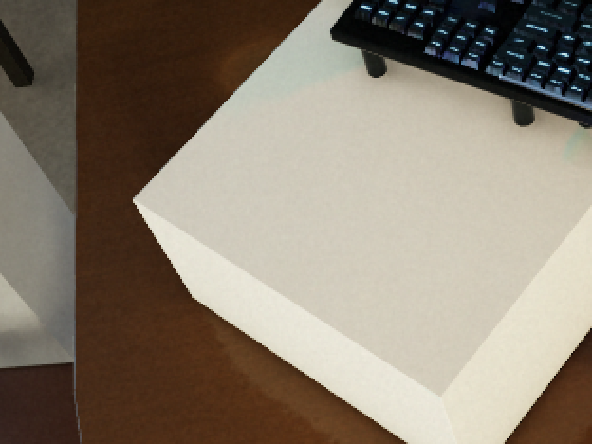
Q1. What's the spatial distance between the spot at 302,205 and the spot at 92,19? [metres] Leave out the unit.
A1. 0.538

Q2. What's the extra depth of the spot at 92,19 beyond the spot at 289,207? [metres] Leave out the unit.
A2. 0.426

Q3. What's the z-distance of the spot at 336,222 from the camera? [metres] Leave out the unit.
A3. 1.016

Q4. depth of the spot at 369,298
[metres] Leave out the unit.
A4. 0.970

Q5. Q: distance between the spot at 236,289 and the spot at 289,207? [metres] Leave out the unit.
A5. 0.090

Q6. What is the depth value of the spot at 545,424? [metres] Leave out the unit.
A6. 1.060

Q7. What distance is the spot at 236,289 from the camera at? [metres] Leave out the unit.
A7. 1.074

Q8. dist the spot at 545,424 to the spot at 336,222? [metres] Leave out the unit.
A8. 0.247

